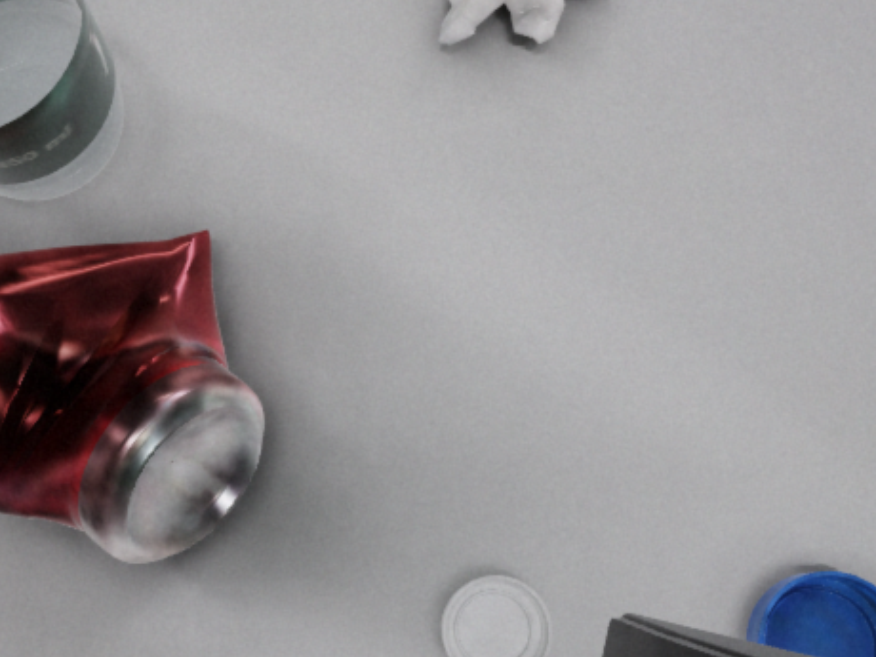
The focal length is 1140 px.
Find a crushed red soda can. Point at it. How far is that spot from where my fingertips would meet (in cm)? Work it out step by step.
Where the fingertips would meet: at (263, 647), depth ≈ 12.4 cm
Crushed red soda can: at (103, 347), depth ≈ 31.4 cm
Ahead = object depth − fingertip depth = 31.4 − 12.4 = 19.0 cm
Right of the fingertips ≈ -5.6 cm
Down from the fingertips ≈ -3.7 cm
Total distance = √(ahead² + right² + down²) = √(19.0² + (-5.6)² + (-3.7)²) = 20.2 cm
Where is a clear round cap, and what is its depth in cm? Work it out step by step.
Location: (494, 633)
Edges: (442, 632), (552, 632)
Apparent size = 552 − 442 = 110 px
Actual size ≈ 3.0 cm
Depth = focal length × actual size / apparent size = 1140 × 3.0 / 110 = 31.1 cm
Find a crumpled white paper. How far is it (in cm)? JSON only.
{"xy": [532, 2], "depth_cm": 34.0}
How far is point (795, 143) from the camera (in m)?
0.347
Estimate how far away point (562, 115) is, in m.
0.351
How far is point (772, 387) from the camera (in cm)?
33.4
